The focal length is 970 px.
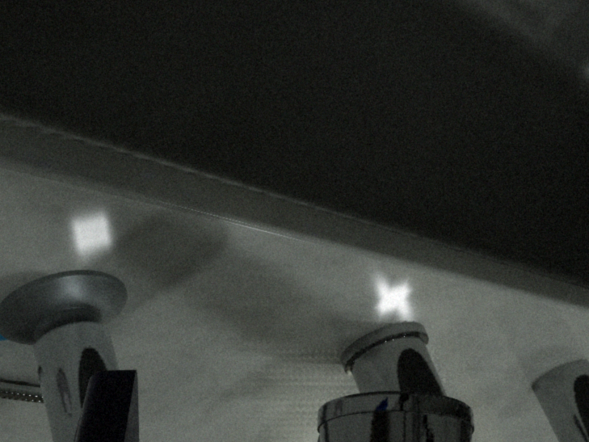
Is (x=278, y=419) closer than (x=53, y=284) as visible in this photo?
No

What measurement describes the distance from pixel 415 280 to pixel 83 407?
344 mm

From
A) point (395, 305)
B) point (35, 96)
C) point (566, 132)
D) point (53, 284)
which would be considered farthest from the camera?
point (566, 132)

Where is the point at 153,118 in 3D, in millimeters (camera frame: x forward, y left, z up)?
(368, 54, 39)

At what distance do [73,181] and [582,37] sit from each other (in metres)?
0.562

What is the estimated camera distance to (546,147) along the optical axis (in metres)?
0.702

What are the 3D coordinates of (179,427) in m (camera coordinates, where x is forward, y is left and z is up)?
(0.524, 0.062, -0.111)

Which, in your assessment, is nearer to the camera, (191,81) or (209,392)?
(191,81)

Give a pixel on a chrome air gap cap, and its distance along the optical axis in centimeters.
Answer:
(585, 401), 64.7 centimeters

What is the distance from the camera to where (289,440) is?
60.3cm

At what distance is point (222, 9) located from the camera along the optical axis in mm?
456

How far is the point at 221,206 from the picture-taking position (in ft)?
1.214

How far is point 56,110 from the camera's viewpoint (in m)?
0.330

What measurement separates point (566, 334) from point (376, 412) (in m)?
0.379

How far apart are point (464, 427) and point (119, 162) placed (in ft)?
0.493

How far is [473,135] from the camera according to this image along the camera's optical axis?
60.8 centimetres

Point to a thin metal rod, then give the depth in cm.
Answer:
(6, 389), 41.1 cm

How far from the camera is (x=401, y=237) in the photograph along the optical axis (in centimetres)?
46.5

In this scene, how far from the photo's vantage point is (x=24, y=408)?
0.443m
